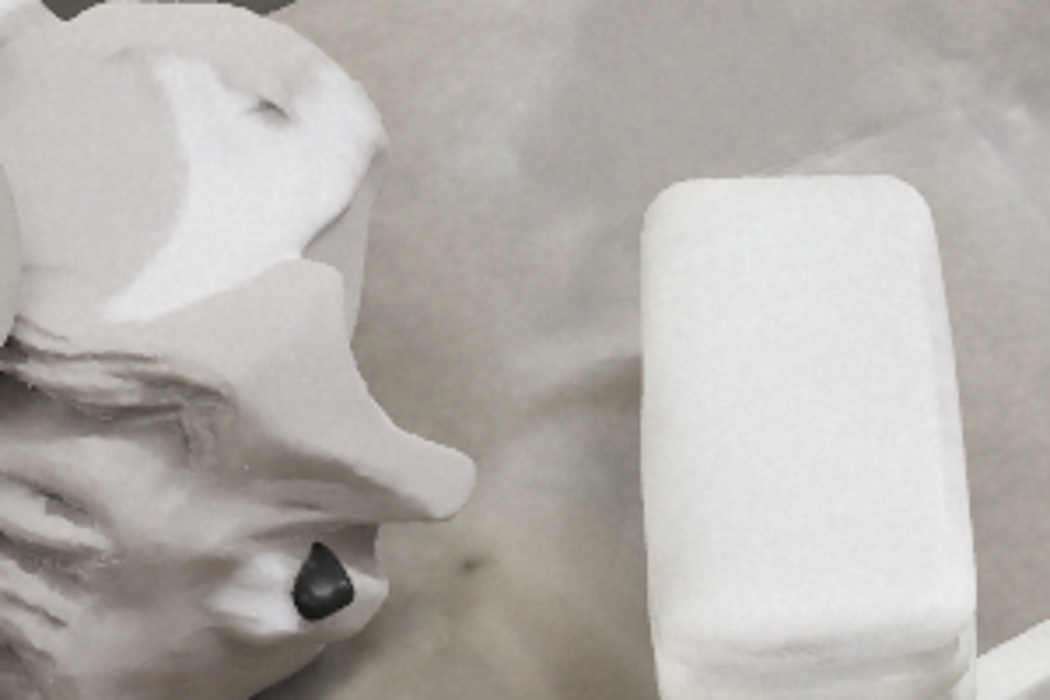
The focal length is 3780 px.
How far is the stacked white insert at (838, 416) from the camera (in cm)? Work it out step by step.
Physical span ≈ 22.6 cm
Edge pixels: (640, 435), (958, 406)
Span in the image = √((958 − 640)² + (435 − 406)²) = 319 px
Distance from the camera = focal length × physical span ÷ span in the image = 3780 × 22.6 ÷ 319 = 267.8 cm
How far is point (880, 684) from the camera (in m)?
2.546
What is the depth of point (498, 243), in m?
3.020
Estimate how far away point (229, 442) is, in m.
2.463
